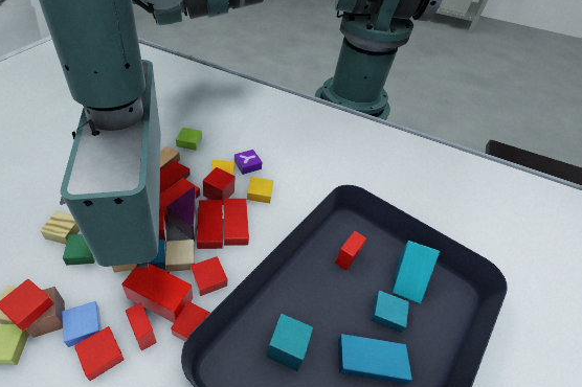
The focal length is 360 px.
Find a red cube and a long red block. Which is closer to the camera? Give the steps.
Red cube: at (217, 180), depth ~ 42.9 cm
Long red block: at (153, 290), depth ~ 32.7 cm
Compare the depths: 32.7 < 42.9
Closer to the camera: long red block
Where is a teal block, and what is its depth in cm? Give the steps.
Position in the image: (415, 265)
Edges: (403, 296), (422, 244)
Span in the image = sqrt((422 - 403)**2 + (296 - 244)**2) = 55 px
Actual span ~ 5.6 cm
Distance = focal length * actual span / span in the image = 360 * 5.6 / 55 = 36.7 cm
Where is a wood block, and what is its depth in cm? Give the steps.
Position in the image: (46, 325)
Edges: (41, 335), (58, 293)
Span in the image = sqrt((58 - 41)**2 + (335 - 293)**2) = 45 px
Actual span ~ 3.8 cm
Distance = focal length * actual span / span in the image = 360 * 3.8 / 45 = 30.4 cm
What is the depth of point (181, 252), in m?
0.373
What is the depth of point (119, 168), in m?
0.211
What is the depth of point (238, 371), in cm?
30.7
